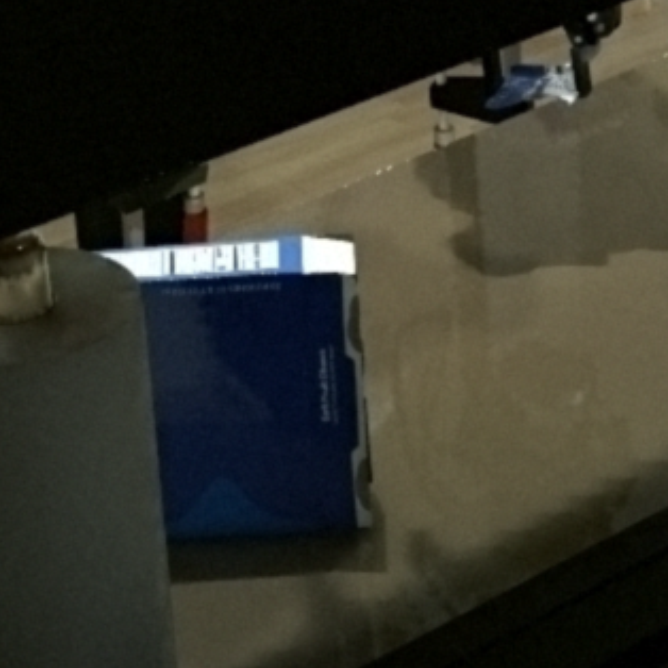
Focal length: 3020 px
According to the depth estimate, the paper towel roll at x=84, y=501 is 4.9 ft from the camera.
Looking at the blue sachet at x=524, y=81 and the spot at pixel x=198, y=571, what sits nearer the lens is the spot at pixel x=198, y=571.
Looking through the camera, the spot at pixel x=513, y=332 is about 6.9 ft away.
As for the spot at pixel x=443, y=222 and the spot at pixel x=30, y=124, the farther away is the spot at pixel x=443, y=222.
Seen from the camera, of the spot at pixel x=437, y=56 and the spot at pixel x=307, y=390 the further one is the spot at pixel x=307, y=390.
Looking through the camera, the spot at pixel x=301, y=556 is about 6.1 ft away.
